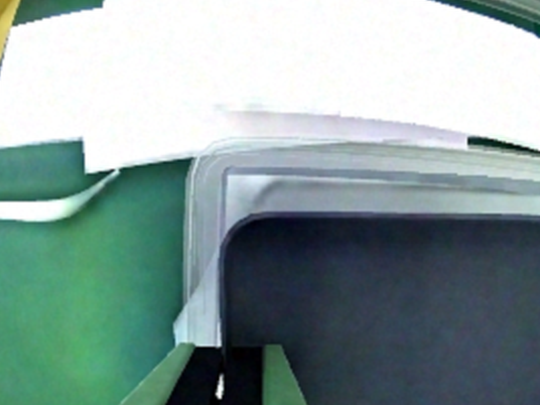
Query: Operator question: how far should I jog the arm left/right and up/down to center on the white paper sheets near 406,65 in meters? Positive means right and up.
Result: [+0.084, +0.125]
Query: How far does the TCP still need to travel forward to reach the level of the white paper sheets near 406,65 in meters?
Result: 0.087
